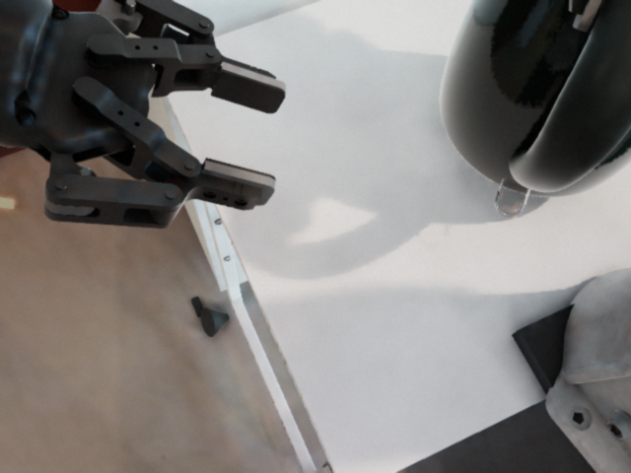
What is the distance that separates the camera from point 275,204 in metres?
0.537

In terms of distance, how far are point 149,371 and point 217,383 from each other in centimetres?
13.0

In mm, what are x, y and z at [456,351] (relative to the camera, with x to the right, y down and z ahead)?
(106, 86, 498)

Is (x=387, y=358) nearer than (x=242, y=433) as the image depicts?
Yes

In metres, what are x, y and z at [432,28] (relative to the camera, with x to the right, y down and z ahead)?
(0.108, -0.193, 0.611)

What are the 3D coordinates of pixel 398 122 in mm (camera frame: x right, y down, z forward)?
(72, -98, 571)

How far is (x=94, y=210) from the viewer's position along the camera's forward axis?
0.301m

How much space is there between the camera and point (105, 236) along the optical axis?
51.94 inches

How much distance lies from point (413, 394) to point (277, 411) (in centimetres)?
70.9

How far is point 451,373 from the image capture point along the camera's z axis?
0.492 m

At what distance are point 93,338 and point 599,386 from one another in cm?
101.0

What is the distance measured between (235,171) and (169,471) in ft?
3.204

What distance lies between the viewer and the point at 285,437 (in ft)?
3.908

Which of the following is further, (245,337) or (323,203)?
(245,337)

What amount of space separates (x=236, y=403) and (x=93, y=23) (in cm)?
97.8

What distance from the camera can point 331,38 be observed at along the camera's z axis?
1.973ft

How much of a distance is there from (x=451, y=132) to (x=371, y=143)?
83mm

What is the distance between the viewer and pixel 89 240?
131.5cm

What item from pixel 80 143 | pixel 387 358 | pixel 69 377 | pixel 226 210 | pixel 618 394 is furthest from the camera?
pixel 69 377

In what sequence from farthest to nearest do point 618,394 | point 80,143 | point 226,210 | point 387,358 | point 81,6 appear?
1. point 81,6
2. point 226,210
3. point 387,358
4. point 618,394
5. point 80,143

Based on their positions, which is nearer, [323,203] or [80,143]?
[80,143]

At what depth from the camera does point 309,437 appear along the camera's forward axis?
1.193 metres

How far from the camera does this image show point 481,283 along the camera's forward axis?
0.520 m
